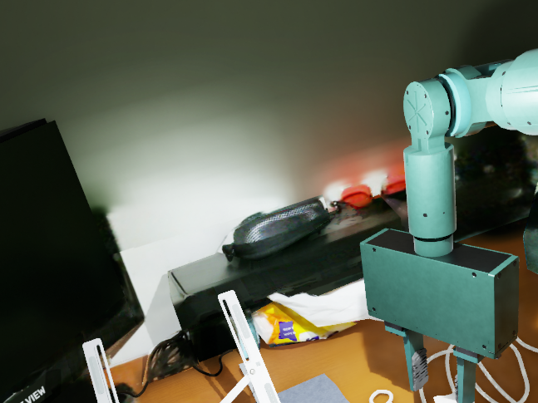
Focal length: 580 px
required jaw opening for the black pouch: 5.9 cm
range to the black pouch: 83.2 cm
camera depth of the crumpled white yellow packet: 82.3 cm
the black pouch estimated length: 16.1 cm
